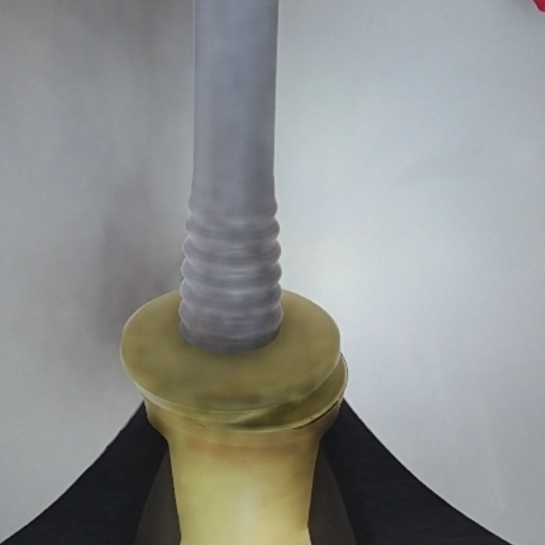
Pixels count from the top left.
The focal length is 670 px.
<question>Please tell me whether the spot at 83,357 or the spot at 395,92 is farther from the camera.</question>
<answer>spot at 83,357</answer>
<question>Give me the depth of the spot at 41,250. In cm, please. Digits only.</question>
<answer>23</answer>
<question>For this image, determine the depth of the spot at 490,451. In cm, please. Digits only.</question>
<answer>28</answer>
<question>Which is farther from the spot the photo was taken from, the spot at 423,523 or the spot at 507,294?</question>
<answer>spot at 507,294</answer>
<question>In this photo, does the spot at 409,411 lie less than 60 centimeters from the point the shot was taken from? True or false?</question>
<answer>true</answer>
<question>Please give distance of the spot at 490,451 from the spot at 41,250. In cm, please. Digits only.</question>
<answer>20</answer>
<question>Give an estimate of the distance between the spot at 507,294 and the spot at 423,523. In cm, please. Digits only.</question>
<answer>18</answer>
